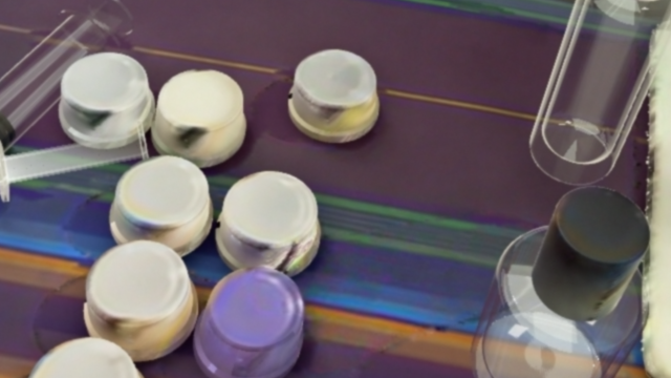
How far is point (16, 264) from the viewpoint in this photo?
0.291 metres

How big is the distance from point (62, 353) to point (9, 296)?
0.040 metres

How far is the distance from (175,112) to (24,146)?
0.182 feet

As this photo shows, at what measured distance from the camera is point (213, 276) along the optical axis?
11.55 inches

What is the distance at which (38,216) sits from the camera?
30.2cm

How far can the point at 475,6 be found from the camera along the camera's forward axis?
1.243ft

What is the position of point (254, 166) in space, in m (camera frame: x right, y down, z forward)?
(-0.028, -0.008, 0.321)

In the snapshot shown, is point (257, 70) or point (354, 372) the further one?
point (257, 70)

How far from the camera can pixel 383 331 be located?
0.938 ft

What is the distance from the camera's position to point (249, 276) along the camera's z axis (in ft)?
0.902

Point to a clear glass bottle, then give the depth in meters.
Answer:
(608, 105), 0.292 meters

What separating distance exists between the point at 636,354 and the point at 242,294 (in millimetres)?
125

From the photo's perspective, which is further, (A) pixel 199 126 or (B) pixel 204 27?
(B) pixel 204 27

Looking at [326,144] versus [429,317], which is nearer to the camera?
[429,317]

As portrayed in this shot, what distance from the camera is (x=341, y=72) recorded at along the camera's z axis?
0.328 m

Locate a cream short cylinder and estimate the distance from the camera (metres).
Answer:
[199,118], 0.310 metres

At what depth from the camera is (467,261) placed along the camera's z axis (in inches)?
11.95

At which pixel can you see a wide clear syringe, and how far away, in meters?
(2, 110), 0.305 meters

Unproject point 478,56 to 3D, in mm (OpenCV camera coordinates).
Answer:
(56, -52, 362)

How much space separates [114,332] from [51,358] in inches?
0.77
